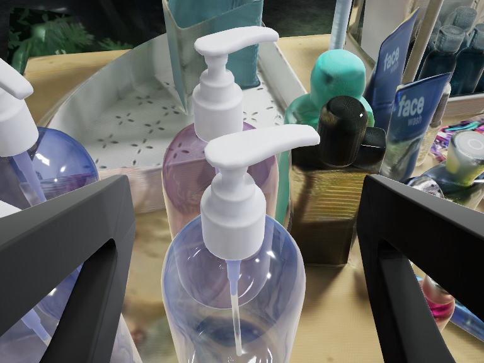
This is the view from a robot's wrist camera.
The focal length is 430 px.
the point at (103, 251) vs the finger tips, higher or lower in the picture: Lower
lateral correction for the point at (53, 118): Left
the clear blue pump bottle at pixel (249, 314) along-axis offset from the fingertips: 46 mm
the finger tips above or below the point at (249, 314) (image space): Above
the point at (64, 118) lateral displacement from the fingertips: 170 mm left
